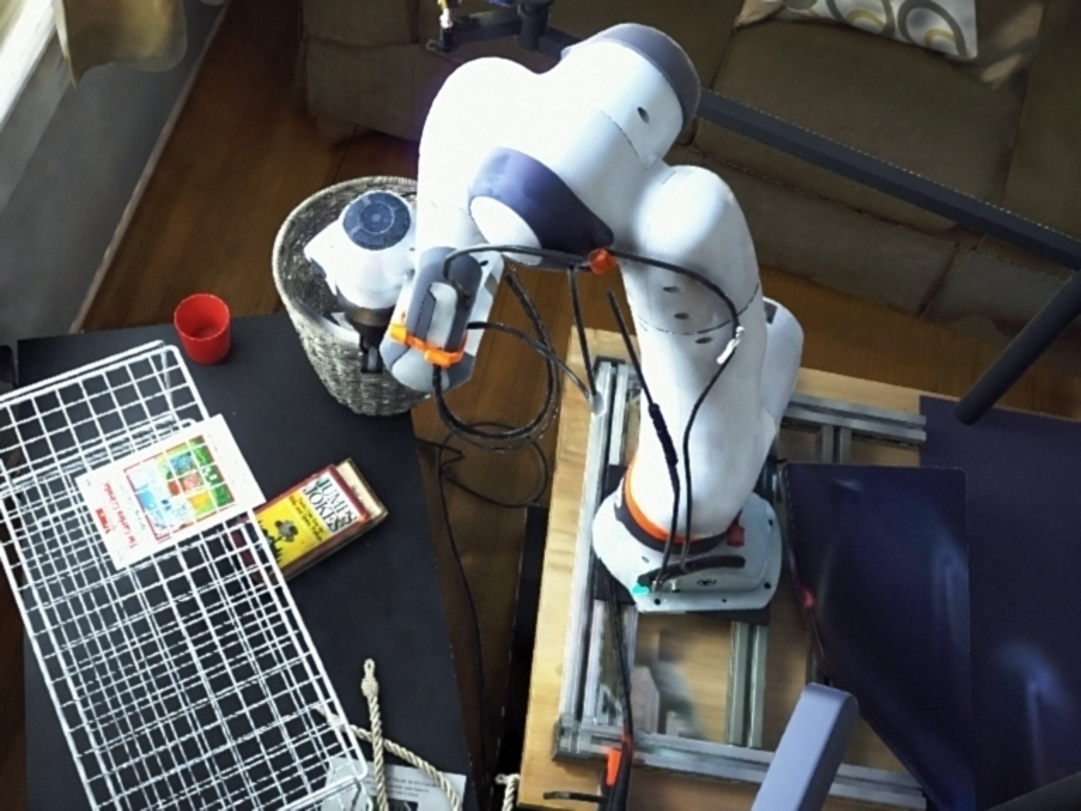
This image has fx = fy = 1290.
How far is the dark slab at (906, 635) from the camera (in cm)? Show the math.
Real size: about 18.9 cm
Opposite edges: (809, 638), (969, 634)
Size in the image = sqrt((969 - 809)^2 + (638 - 634)^2) = 160 px
Distance from the camera = focal length * real size / size in the image = 1290 * 18.9 / 160 = 152.4 cm
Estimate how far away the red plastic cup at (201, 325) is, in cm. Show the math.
Real size: about 10.1 cm
Opposite edges: (201, 294), (201, 362)
Size in the image = 362 - 294 = 68 px
Distance from the camera = focal length * real size / size in the image = 1290 * 10.1 / 68 = 191.6 cm
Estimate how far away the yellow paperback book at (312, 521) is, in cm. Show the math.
Real size: about 10.5 cm
Opposite edges: (292, 488), (329, 550)
Size in the image = sqrt((329 - 292)^2 + (550 - 488)^2) = 72 px
Distance from the camera = focal length * real size / size in the image = 1290 * 10.5 / 72 = 188.1 cm
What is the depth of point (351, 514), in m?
1.784
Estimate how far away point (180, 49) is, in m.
1.794
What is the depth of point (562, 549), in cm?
153.6
